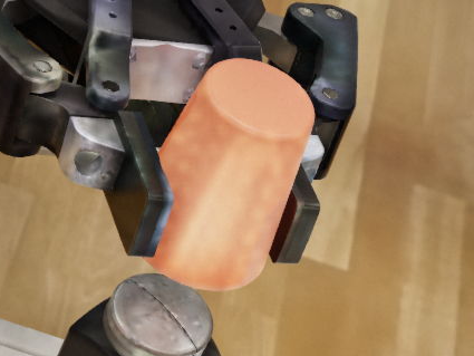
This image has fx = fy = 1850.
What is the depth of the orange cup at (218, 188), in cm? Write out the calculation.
Actual size ≈ 6.2 cm
Opposite edges: (184, 284), (263, 62)
Apparent size = √((263 - 184)² + (284 - 62)²) = 236 px
Distance = focal length × actual size / apparent size = 1850 × 6.2 / 236 = 48.6 cm
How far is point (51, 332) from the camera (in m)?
0.757
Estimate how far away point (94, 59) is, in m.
0.510
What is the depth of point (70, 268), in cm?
78.5
